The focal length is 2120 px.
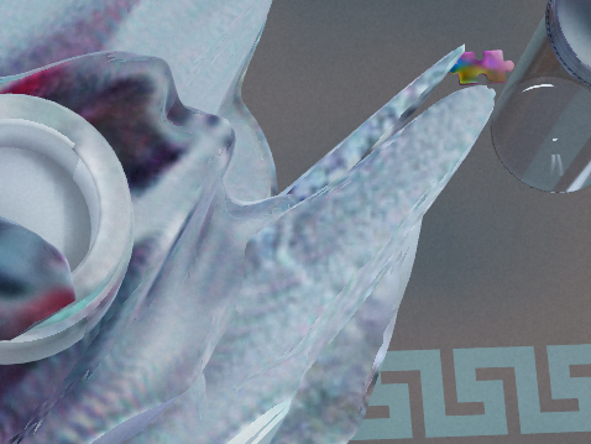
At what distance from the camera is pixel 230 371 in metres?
0.729

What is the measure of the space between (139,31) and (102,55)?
0.062 m

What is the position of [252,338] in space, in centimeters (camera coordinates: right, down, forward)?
(-1.5, 4.0, 73.1)

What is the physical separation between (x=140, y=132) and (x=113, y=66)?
3.2 cm

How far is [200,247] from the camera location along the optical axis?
28.59 inches

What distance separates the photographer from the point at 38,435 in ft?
2.255

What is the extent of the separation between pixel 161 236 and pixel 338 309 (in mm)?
77

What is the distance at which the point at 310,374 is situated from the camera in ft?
2.444

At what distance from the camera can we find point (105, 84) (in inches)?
28.38

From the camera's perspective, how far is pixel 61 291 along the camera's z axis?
632 mm

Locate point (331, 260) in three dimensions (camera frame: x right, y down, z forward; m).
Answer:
(0.013, 0.013, 0.730)

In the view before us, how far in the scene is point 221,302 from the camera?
0.724m

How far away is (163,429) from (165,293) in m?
0.046

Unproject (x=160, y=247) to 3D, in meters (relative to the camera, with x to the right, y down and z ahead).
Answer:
(-0.044, 0.008, 0.691)

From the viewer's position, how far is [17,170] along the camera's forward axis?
0.683 m

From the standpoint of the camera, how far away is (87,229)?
0.680 m
